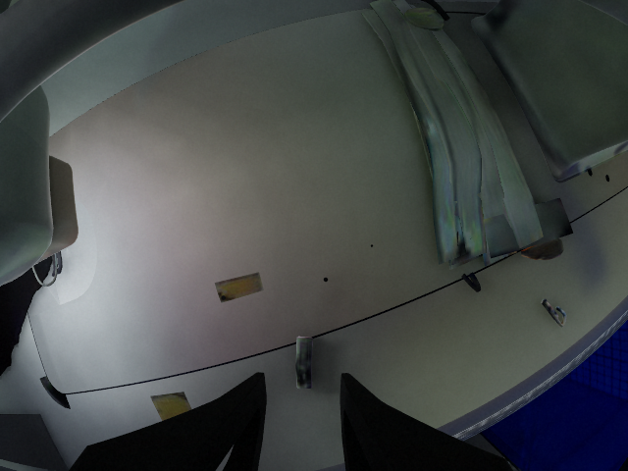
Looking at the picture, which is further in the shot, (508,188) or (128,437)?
(508,188)

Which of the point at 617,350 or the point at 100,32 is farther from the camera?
the point at 617,350

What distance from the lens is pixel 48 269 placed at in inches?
5.57

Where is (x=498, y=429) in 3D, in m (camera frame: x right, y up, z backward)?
(0.567, -0.594, -0.671)

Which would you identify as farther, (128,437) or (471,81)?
(471,81)

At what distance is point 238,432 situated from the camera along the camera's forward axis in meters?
0.066

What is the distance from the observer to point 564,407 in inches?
22.86

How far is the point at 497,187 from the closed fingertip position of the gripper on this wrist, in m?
0.135

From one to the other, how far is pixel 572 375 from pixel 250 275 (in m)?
1.126

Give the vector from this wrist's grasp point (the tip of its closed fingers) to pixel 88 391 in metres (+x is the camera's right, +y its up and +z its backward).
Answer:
(-0.139, -0.042, -0.032)

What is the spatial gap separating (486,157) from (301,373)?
5.60 inches

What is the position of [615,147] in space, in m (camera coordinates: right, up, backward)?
(0.235, 0.068, -0.144)

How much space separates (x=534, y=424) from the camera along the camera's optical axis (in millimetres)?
600

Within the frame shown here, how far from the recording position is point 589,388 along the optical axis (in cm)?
58.0

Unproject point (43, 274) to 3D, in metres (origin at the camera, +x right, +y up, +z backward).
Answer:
(-0.176, -0.025, -0.140)

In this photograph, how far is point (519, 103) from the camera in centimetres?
15.2

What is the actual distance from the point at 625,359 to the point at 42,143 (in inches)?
40.94

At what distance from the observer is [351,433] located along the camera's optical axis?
0.085 m

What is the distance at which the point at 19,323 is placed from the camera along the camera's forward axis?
13.7cm

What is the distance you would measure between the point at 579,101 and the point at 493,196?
79mm

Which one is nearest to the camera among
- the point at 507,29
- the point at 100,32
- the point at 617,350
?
the point at 100,32

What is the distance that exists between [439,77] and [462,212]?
75 millimetres

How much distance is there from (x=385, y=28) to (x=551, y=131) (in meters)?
0.121

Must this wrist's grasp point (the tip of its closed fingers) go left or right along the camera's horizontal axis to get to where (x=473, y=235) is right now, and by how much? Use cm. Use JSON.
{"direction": "right", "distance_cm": 8.7}

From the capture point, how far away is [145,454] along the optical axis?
0.036m

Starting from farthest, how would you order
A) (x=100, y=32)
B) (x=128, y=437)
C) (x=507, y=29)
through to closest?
1. (x=507, y=29)
2. (x=128, y=437)
3. (x=100, y=32)

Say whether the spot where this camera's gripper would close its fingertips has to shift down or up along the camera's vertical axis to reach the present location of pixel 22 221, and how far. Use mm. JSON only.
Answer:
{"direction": "up", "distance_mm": 60}
